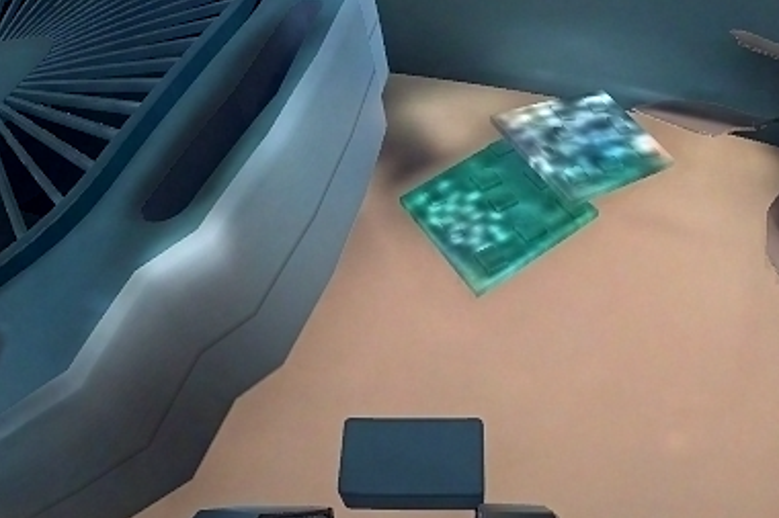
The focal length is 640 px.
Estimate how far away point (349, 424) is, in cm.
8.9
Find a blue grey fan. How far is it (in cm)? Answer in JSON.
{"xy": [175, 209], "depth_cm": 11.5}
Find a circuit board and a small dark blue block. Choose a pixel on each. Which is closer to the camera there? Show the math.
Circuit board: pixel (572, 158), depth ≈ 17.4 cm
Small dark blue block: pixel (384, 476), depth ≈ 8.4 cm
Comparison: 8.4 < 17.4
Closer to the camera: small dark blue block
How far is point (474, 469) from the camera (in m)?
0.084
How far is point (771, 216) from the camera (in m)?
0.166
